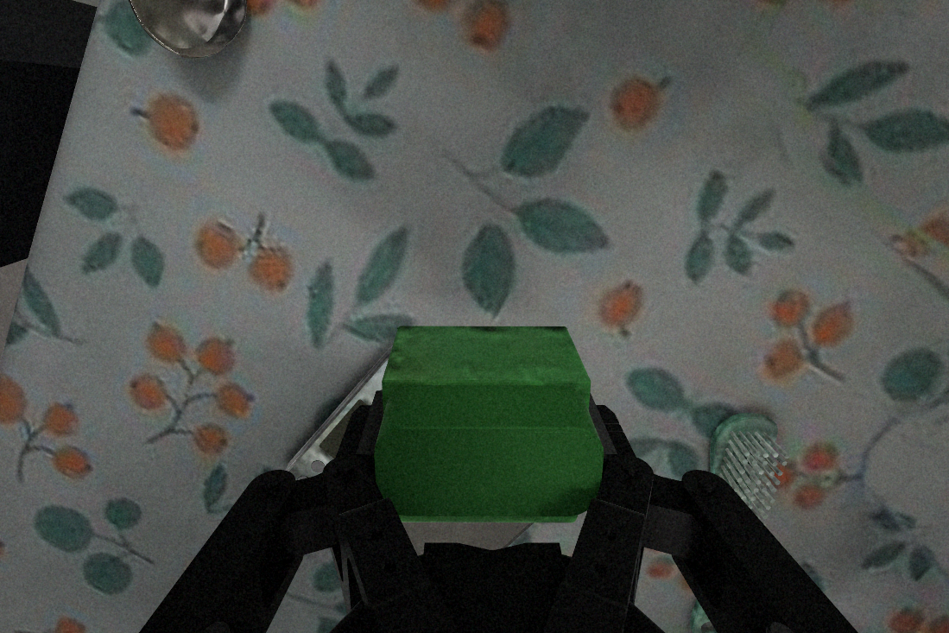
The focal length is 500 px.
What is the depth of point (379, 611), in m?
0.09
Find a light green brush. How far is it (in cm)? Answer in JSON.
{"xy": [739, 442], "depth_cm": 26.4}
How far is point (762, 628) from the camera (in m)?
0.10
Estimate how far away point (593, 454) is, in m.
0.13
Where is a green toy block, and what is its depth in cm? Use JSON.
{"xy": [458, 386], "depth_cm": 14.7}
